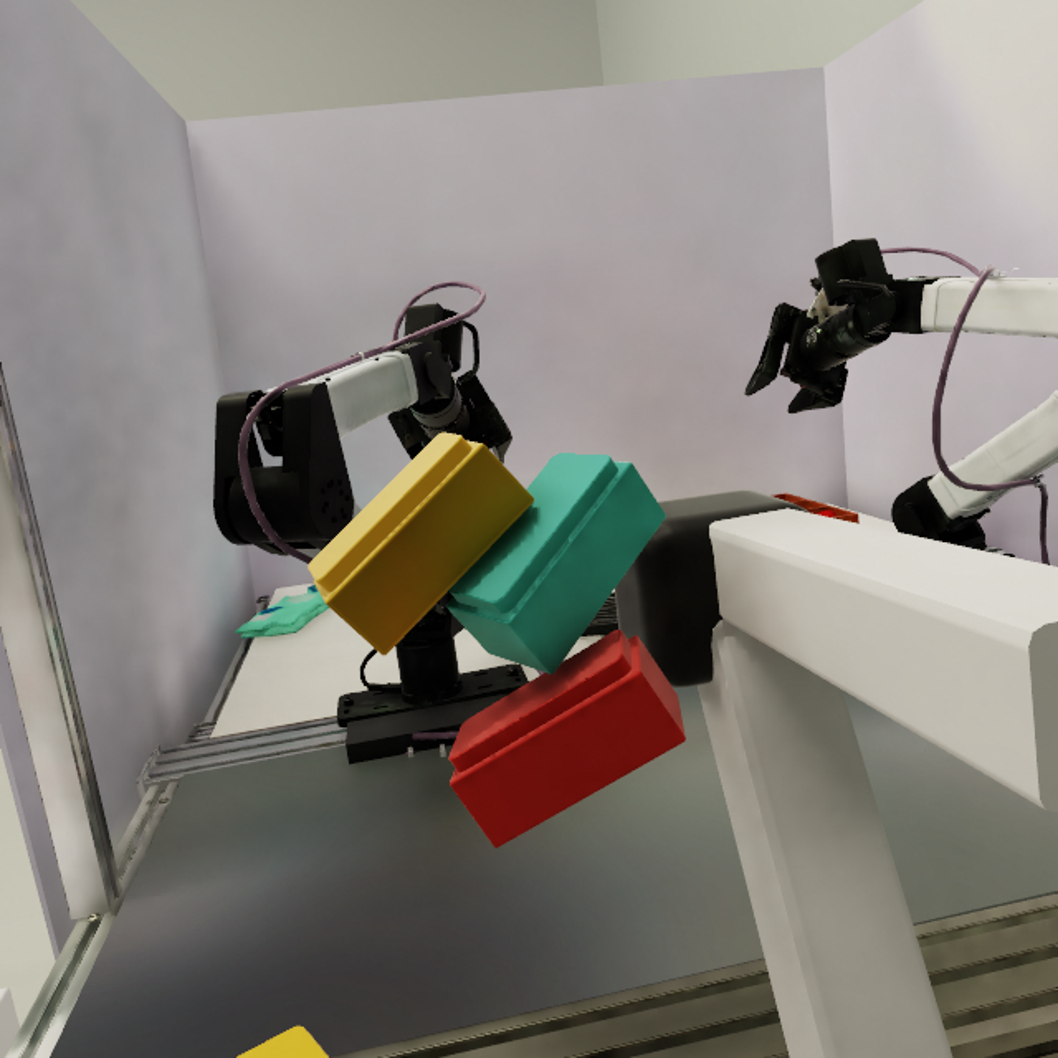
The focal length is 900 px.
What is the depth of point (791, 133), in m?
1.706
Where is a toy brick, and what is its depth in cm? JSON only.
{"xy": [536, 587], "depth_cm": 25.2}
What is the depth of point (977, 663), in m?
0.166
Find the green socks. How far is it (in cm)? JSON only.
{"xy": [306, 605], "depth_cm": 146.8}
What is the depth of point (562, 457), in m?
0.285
